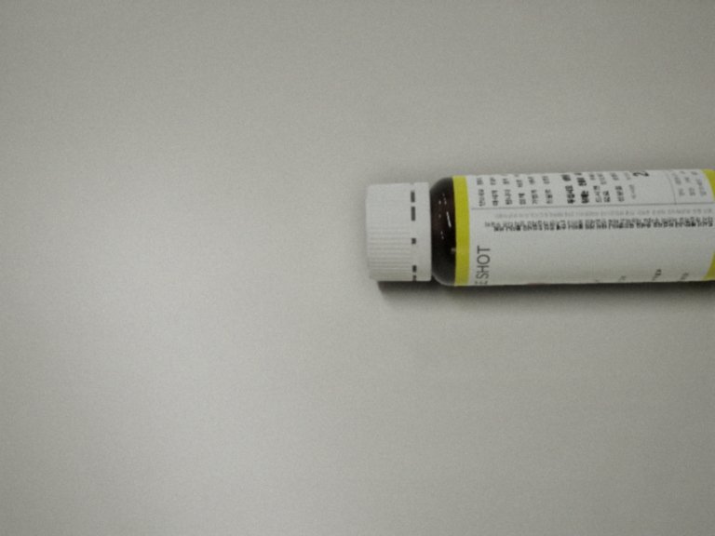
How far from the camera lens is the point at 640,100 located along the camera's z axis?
204mm

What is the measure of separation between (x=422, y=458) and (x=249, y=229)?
0.067 metres

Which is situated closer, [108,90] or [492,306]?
[492,306]

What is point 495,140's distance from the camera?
0.203 metres

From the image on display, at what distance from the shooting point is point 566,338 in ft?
0.611

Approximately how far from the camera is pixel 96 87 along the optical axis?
21.5cm

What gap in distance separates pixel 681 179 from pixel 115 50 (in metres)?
0.144

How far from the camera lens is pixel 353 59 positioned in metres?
0.213

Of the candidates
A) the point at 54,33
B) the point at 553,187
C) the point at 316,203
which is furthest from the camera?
the point at 54,33

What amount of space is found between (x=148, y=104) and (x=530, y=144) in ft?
0.317

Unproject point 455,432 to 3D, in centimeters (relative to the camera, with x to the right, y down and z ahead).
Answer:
(2.1, 3.6, 18.1)

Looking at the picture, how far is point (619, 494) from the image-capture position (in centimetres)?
17.4

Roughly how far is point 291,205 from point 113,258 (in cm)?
4.5

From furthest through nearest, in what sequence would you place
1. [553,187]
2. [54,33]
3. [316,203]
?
[54,33] → [316,203] → [553,187]

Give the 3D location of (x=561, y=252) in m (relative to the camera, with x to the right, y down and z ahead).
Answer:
(0.042, -0.003, 0.171)

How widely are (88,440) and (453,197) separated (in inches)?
3.80

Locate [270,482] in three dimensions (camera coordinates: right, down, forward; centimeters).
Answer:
(-1.9, 4.6, 18.0)

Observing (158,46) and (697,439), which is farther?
(158,46)

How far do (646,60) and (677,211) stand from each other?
2.24 inches

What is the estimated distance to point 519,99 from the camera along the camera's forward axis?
207 millimetres

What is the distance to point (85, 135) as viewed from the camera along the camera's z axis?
0.211 meters

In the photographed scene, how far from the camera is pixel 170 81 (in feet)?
0.704
